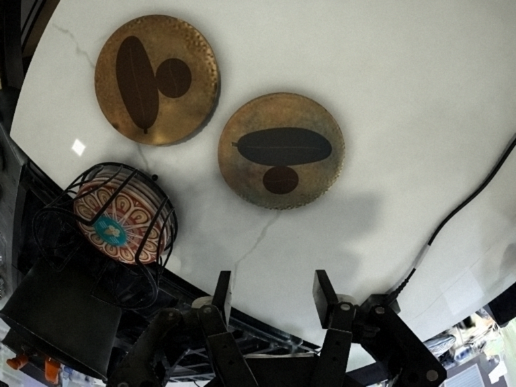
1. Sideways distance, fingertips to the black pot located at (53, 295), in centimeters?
Looks like 23.9 centimeters to the left.
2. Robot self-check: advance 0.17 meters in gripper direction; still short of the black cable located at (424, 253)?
No.
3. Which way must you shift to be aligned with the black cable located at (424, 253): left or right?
right
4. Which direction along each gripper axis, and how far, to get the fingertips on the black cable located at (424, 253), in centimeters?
You'd move 19.5 centimeters to the right, 3.6 centimeters down and 7.8 centimeters forward.
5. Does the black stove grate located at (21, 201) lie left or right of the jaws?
The black stove grate located at (21, 201)? left.
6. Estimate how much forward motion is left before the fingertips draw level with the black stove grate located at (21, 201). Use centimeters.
4.0 centimeters in the pointing direction.
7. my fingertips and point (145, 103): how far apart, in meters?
0.157 meters from the fingertips.
